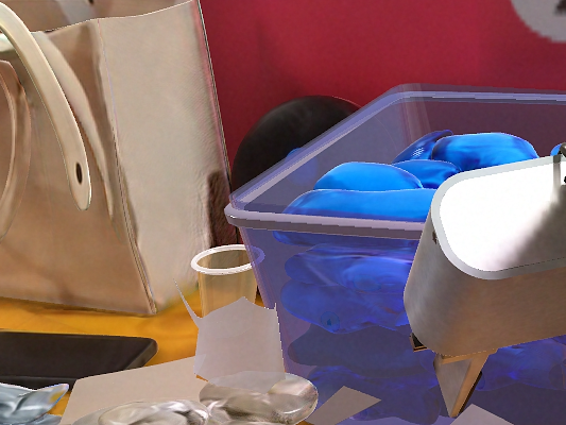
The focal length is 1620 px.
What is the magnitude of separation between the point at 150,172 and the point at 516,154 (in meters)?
0.28

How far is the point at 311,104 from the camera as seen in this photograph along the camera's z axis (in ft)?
3.86

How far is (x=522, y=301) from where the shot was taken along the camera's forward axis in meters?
0.65

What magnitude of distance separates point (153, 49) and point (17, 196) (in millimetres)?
152

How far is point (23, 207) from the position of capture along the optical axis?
116.6 cm

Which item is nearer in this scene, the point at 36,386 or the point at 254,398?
the point at 254,398

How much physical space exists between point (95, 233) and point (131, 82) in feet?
0.36

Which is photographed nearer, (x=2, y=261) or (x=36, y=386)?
(x=36, y=386)

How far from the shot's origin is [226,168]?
4.082 feet

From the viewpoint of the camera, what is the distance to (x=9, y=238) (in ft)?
3.91

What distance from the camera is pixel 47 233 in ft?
3.84

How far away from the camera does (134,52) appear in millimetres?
1146

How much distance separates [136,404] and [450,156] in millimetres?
286

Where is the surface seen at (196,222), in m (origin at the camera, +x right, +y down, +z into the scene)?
(-0.064, 0.008, 1.204)

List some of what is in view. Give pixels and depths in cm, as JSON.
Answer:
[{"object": "clear plastic pouch", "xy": [255, 366], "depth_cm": 92.2}]

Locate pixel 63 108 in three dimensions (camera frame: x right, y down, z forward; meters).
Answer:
(-0.145, -0.068, 1.068)

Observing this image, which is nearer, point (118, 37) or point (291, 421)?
point (291, 421)

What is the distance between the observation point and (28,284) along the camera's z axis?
1214mm
